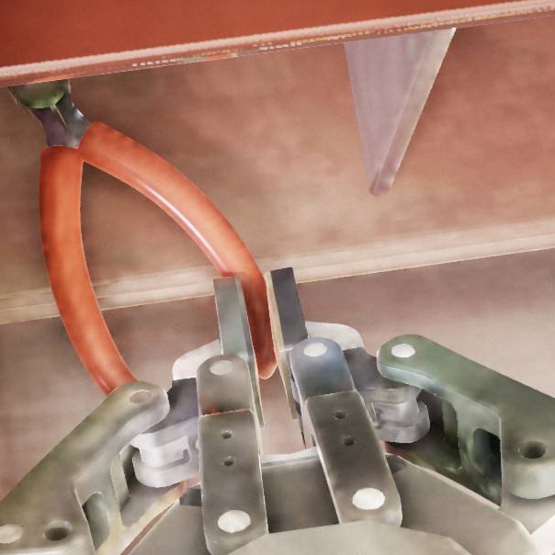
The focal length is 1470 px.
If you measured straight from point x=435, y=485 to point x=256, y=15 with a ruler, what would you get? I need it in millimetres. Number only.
97
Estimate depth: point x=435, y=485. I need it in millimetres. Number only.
286
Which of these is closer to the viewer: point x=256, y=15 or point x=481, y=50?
point x=256, y=15
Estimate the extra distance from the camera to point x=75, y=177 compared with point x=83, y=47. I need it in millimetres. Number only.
95
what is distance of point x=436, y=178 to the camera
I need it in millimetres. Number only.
412
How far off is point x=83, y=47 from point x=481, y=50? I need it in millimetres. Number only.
173
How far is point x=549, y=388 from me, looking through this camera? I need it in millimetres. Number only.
407
